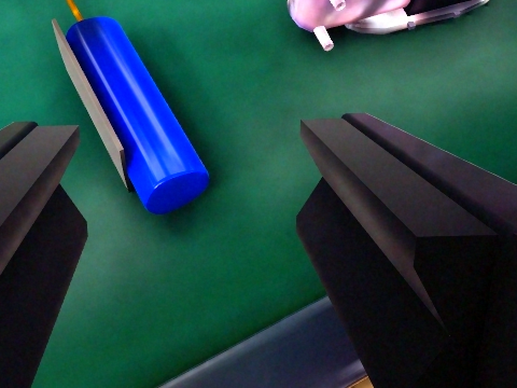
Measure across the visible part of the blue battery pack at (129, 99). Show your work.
Actual size: about 2.3 cm
Edges: (92, 122), (156, 84)
Size in the image = sqrt((156 - 92)^2 + (122 - 84)^2) = 74 px
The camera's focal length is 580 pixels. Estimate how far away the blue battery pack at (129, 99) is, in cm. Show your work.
Distance = focal length * actual size / size in the image = 580 * 2.3 / 74 = 18.0 cm
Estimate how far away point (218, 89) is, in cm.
19.0
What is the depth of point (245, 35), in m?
0.201
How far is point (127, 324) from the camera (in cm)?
15.4
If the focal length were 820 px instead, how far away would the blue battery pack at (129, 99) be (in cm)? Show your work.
Distance = focal length * actual size / size in the image = 820 * 2.3 / 74 = 25.5 cm
